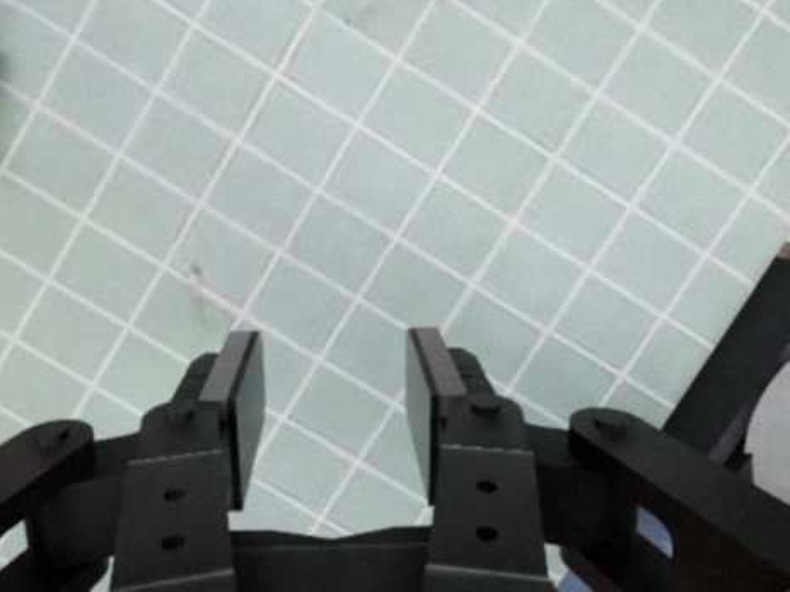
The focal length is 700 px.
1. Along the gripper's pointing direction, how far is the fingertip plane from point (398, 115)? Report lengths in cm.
22.4 centimetres ahead.
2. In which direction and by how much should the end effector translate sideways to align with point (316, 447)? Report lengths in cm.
Close to 1.1 centimetres to the left.
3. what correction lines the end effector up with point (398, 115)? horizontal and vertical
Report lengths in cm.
Jog 3.3 centimetres to the right and 4.4 centimetres up.
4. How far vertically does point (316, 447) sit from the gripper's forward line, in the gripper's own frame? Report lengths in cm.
13.4 centimetres down relative to the gripper axis.
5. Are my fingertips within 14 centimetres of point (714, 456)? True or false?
false
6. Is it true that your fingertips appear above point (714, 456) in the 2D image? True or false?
True.
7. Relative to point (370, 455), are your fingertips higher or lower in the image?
The fingertips are higher in the image.
